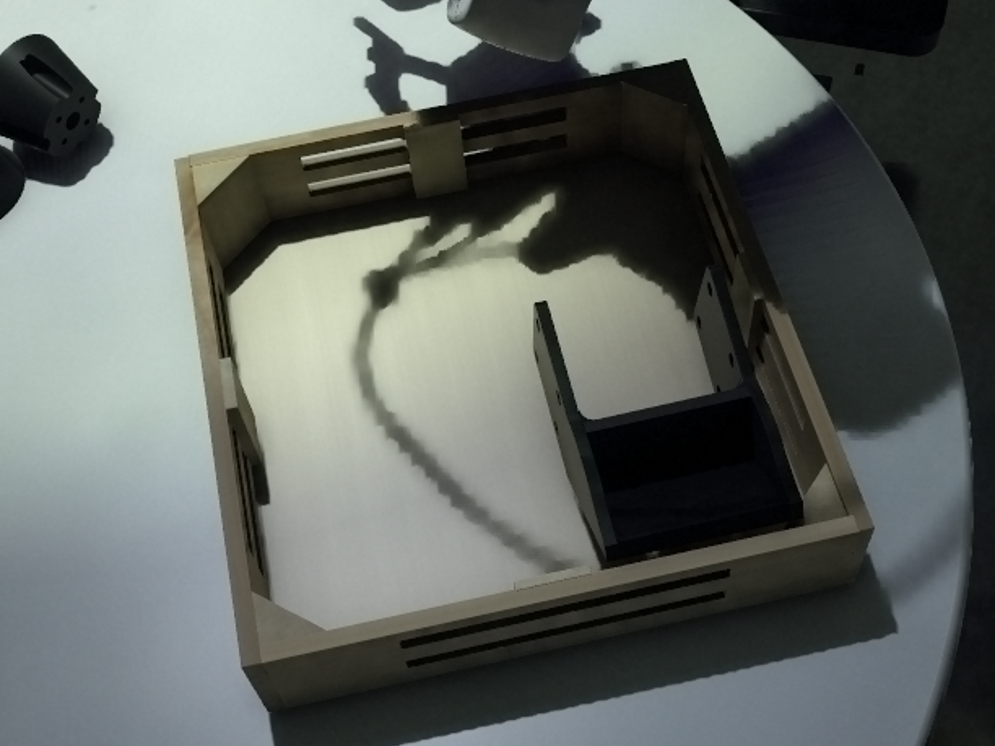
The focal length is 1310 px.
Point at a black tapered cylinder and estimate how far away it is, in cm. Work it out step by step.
Position in the image: (18, 85)
Edge pixels: (4, 136), (75, 65)
Apparent span = sqrt((75 - 4)^2 + (136 - 65)^2) = 100 px
Physical span: about 5.7 cm
Distance from the camera = focal length * physical span / apparent span = 1310 * 5.7 / 100 = 74.7 cm
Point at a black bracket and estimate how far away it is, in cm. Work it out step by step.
Position in the image: (709, 457)
Edge pixels: (558, 440), (760, 385)
Apparent span = sqrt((760 - 558)^2 + (440 - 385)^2) = 209 px
Physical span: about 9.9 cm
Distance from the camera = focal length * physical span / apparent span = 1310 * 9.9 / 209 = 62.1 cm
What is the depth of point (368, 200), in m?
0.737
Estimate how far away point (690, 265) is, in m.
0.706
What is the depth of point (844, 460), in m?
0.586
